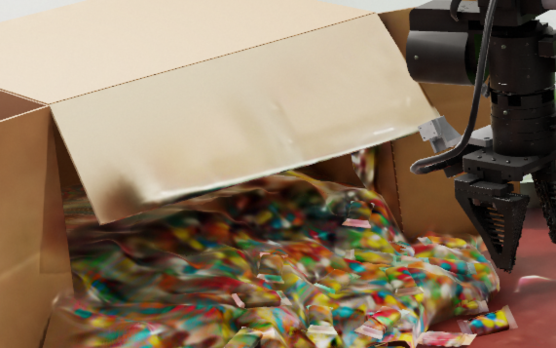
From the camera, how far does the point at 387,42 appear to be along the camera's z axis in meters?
2.212

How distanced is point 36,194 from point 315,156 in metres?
0.294

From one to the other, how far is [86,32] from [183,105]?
0.266 m

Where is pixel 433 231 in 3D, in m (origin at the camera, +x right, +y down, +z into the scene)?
(0.177, 0.065, 2.318)

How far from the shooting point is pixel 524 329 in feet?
7.029

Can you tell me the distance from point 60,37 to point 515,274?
57.7 centimetres

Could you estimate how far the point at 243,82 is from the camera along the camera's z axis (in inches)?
83.18

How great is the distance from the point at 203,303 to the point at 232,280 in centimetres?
6.4

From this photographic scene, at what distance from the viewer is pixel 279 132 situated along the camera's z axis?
2098mm

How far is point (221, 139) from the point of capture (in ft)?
6.775

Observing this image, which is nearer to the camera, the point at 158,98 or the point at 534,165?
the point at 534,165

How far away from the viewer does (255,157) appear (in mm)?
2071

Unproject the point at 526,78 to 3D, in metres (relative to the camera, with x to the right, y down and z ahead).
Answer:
(0.211, -0.081, 1.739)

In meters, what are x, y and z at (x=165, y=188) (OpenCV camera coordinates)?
(-0.111, 0.014, 2.010)

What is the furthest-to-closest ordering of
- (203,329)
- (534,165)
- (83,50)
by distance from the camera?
1. (83,50)
2. (203,329)
3. (534,165)

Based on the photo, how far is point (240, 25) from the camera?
88.10 inches

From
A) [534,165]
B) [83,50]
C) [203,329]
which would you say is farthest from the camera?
[83,50]

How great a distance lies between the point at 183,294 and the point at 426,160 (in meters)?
0.421

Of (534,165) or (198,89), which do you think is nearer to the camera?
(534,165)

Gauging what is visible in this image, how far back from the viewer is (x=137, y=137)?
2.029 m

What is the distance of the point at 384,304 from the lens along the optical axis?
83.90 inches

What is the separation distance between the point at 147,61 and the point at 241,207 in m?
0.215
